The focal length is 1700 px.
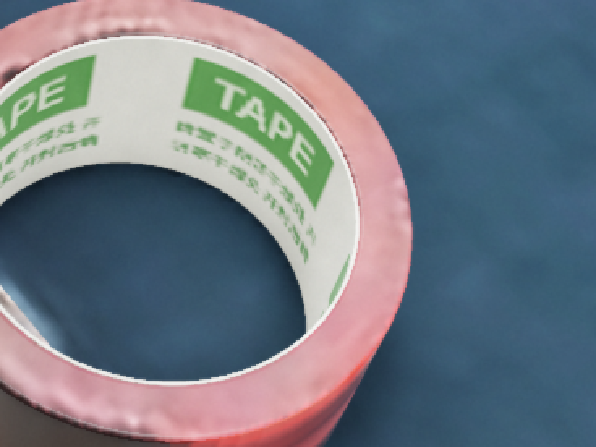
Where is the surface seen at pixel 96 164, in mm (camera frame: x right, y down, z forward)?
(-45, -13, 375)

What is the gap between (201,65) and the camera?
0.343m

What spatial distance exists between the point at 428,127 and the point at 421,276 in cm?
4.0

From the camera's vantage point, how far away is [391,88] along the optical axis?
40.2 centimetres

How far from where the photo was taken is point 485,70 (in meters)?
0.411

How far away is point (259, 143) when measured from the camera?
0.355m

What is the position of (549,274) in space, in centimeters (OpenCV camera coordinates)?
(5.7, 1.1, 38.4)

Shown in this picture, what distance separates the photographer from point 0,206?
364mm

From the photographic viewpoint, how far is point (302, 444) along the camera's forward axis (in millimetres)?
322

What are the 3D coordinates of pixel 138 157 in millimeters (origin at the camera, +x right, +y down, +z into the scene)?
(-35, -14, 373)

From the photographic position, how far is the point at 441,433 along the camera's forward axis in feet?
1.175

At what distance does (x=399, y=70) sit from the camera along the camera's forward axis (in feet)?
1.330

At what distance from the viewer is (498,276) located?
1.250ft
